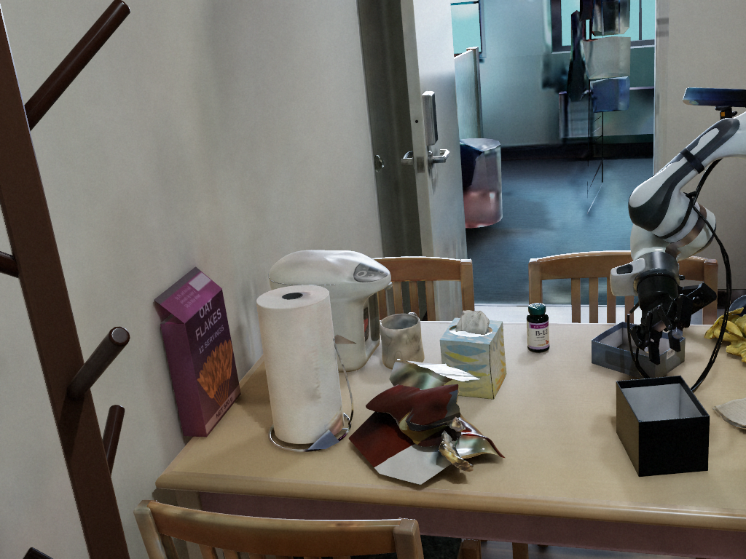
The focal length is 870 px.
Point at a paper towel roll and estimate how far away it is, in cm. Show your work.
Position in the image: (291, 343)
Edges: (300, 285), (324, 449)
Span in the image = √((324 - 300)² + (449 - 285)²) = 166 px
Physical span ≈ 32.3 cm
Depth = focal length · physical span / span in the image = 870 · 32.3 / 166 = 169.3 cm
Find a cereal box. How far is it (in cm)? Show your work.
Position in the image: (189, 344)
Edges: (183, 275), (216, 424)
Span in the image = √((216 - 183)² + (424 - 275)²) = 153 px
Physical span ≈ 32.0 cm
Depth = focal length · physical span / span in the image = 870 · 32.0 / 153 = 182.0 cm
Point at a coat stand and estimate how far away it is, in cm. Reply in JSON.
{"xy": [63, 375], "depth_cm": 91.1}
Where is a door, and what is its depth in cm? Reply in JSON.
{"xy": [442, 234], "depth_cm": 342.8}
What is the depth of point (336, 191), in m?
2.776
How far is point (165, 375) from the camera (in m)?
1.748
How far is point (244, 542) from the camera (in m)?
1.345
